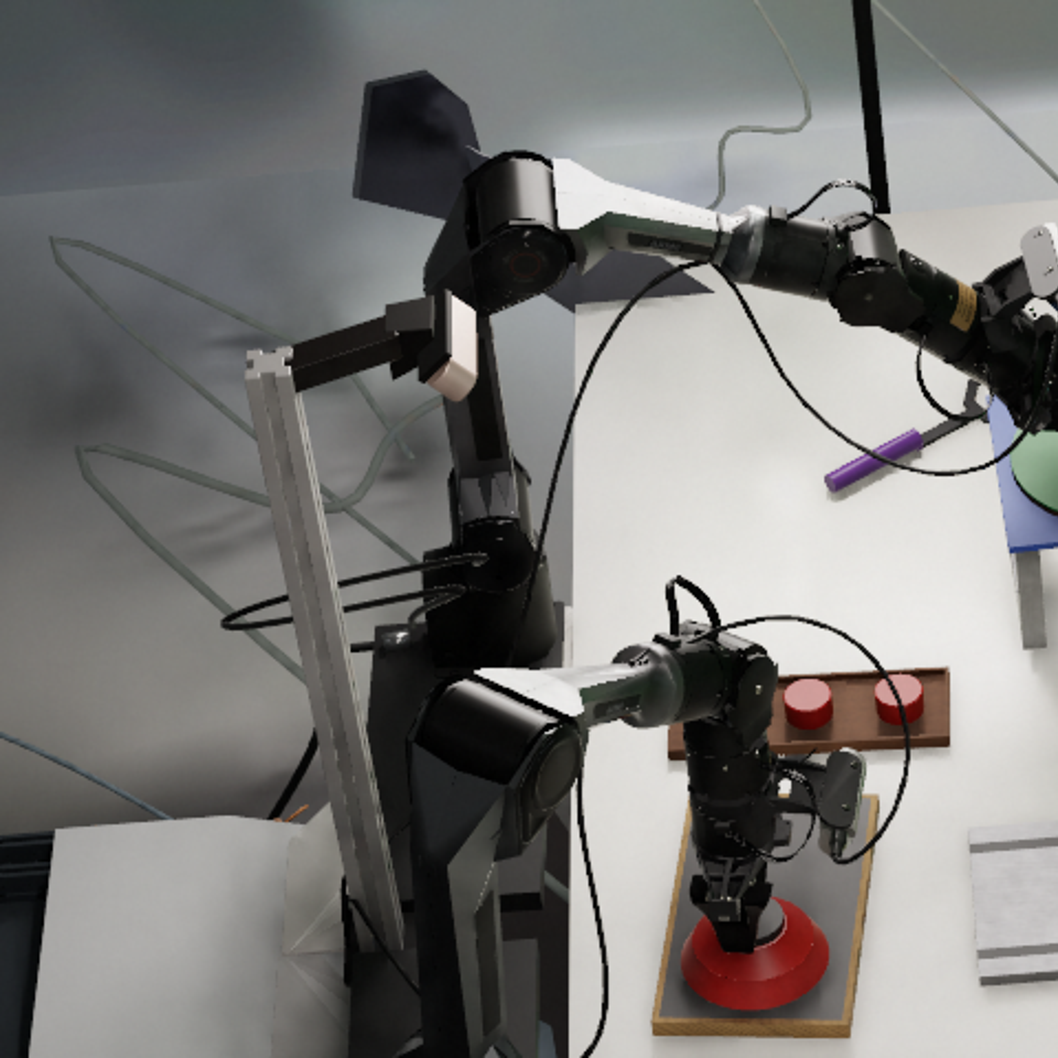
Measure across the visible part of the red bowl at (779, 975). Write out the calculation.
True span ~ 10.4 cm
Opposite edges: (683, 976), (826, 938)
Apparent span = sqrt((826 - 683)**2 + (976 - 938)**2) = 148 px
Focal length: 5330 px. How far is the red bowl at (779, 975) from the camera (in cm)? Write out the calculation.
Depth = focal length * true span / apparent span = 5330 * 10.4 / 148 = 374.5 cm
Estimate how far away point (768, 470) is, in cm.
420.0
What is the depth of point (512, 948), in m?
3.805
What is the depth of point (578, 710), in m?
3.389
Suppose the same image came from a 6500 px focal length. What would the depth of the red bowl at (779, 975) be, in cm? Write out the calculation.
Depth = focal length * true span / apparent span = 6500 * 10.4 / 148 = 456.8 cm
